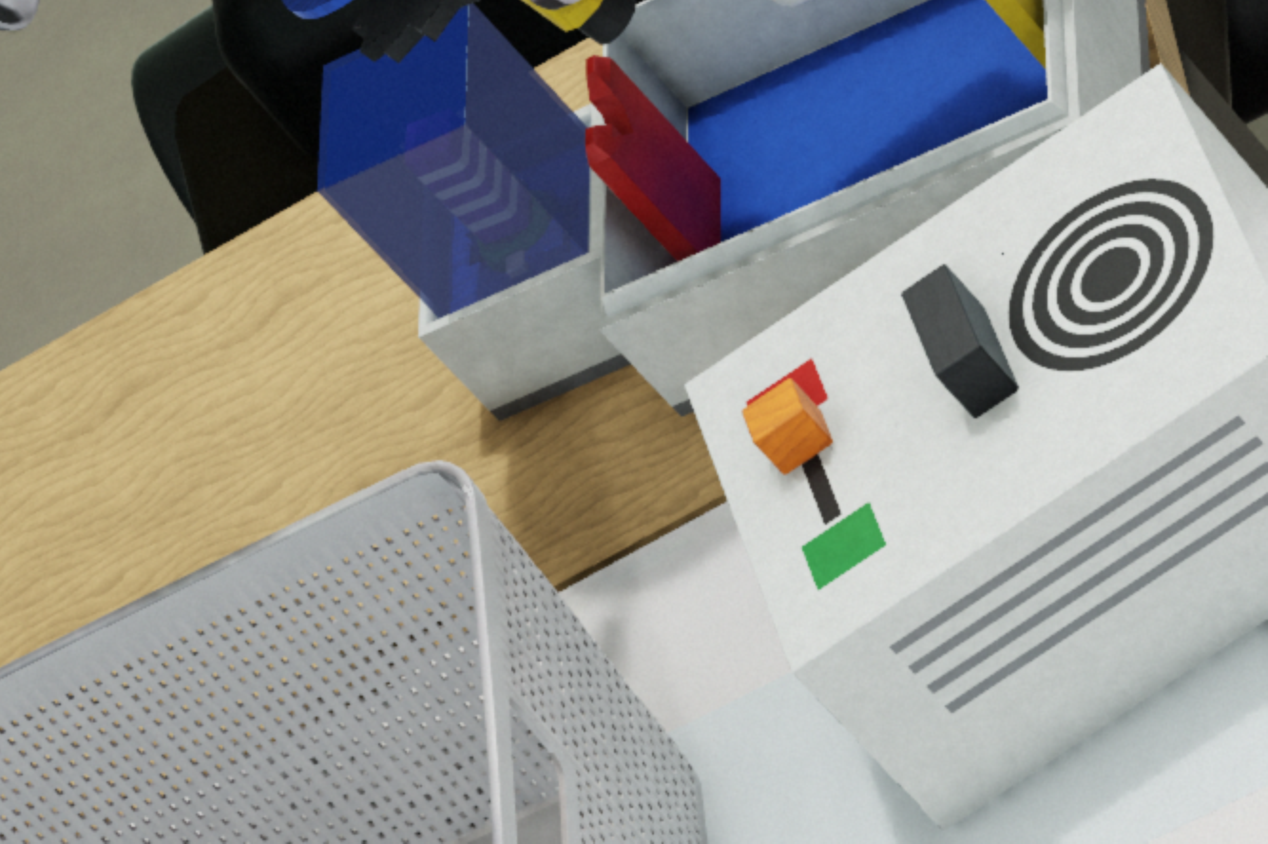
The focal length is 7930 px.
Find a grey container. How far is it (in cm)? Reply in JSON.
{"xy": [654, 795], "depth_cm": 232.3}
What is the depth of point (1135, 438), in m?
2.23
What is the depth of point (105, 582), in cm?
260.5
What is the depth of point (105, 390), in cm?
267.3
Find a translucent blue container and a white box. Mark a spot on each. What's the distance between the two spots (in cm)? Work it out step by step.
Translucent blue container: pixel (516, 200), depth ≈ 247.5 cm
White box: pixel (1101, 291), depth ≈ 227.4 cm
Gap in the image plane ≈ 15.7 cm
Depth gap = 247.5 − 227.4 = 20.1 cm
Distance = √(gap in the image plane² + depth gap²) = √(15.7² + 20.1²) = 25.5 cm
